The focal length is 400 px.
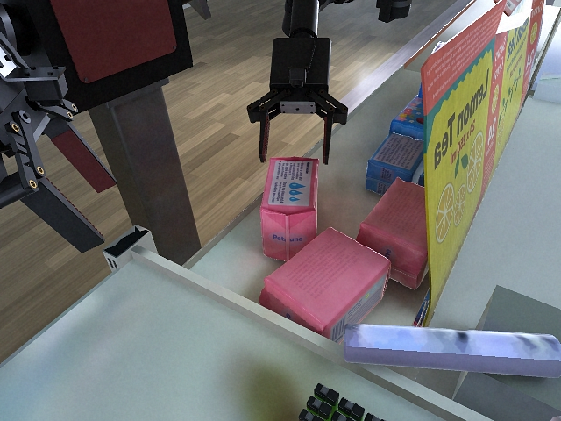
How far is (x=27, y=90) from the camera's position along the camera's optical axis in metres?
0.295

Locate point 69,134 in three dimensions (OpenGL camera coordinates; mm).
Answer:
(-199, 72, -374)

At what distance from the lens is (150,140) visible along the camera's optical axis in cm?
96.1

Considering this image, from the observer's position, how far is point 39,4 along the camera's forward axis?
0.667 metres

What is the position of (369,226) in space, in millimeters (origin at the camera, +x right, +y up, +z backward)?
(120, -22, -534)

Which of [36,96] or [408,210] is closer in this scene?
[36,96]

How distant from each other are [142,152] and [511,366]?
85.8 centimetres

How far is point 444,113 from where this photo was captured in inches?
16.02

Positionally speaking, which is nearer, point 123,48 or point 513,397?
point 513,397

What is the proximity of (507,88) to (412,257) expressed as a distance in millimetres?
400

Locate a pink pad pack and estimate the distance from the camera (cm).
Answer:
[281,234], 55.7 cm

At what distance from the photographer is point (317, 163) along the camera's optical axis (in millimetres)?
620

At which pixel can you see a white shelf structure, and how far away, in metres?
(114, 250), 0.528 metres

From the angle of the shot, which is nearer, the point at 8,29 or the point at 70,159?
the point at 70,159

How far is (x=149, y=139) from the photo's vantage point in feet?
3.143

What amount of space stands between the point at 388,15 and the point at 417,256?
68.3 cm

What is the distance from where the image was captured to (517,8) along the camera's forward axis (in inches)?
24.39

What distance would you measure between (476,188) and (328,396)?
1.404ft

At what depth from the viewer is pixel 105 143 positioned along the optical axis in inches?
38.56
